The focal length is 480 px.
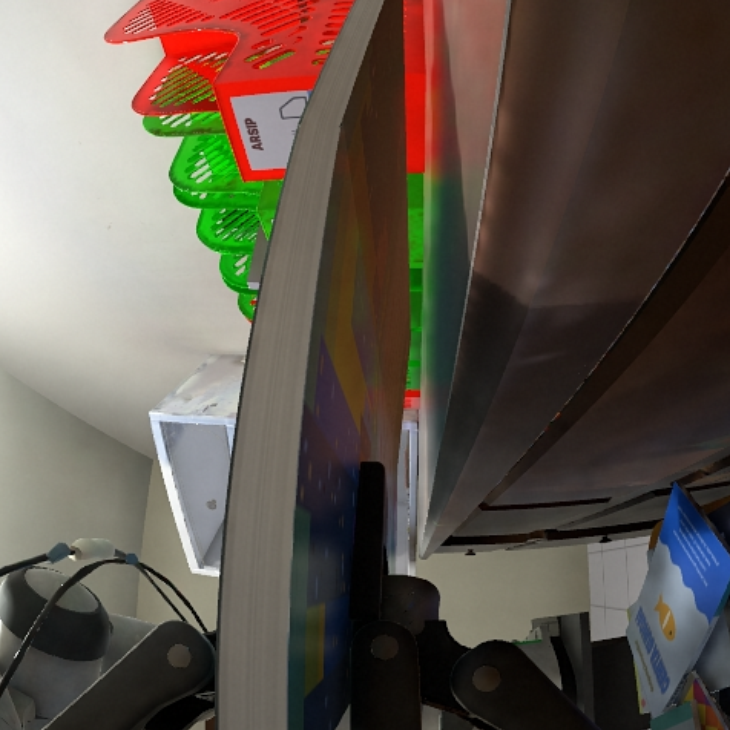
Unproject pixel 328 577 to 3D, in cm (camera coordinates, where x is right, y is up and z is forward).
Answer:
(-0.6, -3.2, 6.8)

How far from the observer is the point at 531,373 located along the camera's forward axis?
6.8 cm

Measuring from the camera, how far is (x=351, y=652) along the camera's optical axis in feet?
0.260

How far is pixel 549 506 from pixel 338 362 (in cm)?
41.1

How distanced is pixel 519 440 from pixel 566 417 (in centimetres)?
8.8

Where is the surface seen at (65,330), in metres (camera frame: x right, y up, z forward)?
(-0.823, 0.074, 1.154)

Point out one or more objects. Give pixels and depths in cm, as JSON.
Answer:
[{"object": "green basket", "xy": [215, 206], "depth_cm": 49.1}, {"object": "textbook", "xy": [322, 407], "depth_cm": 6.7}, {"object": "red basket", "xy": [213, 8], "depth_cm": 31.4}]

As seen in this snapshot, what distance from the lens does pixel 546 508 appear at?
0.429 m

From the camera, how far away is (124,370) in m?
1.380

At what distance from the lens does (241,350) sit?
118.6 cm

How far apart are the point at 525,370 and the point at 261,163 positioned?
28.5 centimetres

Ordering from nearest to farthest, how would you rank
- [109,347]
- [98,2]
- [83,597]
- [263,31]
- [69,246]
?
[263,31]
[83,597]
[98,2]
[69,246]
[109,347]

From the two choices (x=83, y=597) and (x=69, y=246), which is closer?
(x=83, y=597)

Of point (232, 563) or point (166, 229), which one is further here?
point (166, 229)

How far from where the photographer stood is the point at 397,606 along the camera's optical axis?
87 mm

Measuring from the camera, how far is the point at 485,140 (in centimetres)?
3.9

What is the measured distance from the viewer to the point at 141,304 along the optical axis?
39.41 inches

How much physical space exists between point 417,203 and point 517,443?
0.274m
